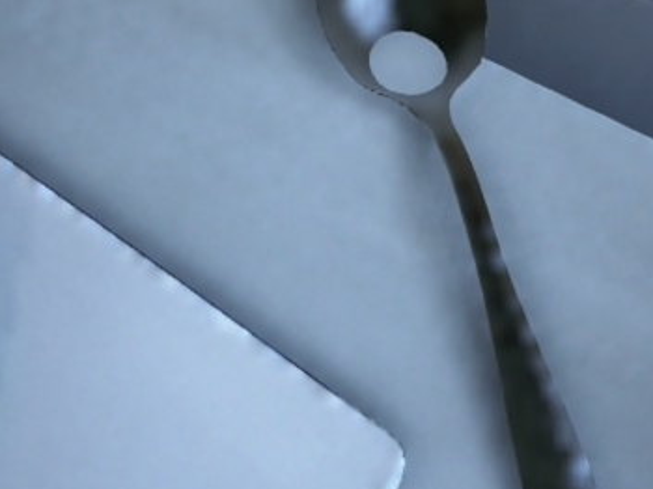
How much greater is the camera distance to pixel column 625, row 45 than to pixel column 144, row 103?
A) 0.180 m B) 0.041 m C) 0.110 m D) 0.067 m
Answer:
D
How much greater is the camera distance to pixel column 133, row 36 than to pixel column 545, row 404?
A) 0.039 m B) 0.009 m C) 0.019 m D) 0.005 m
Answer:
A
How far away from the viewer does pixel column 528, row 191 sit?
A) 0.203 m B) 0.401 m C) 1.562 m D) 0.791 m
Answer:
A
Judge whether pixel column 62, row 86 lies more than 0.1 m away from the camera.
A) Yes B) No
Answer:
A
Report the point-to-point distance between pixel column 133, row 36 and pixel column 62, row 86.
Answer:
0.018 m
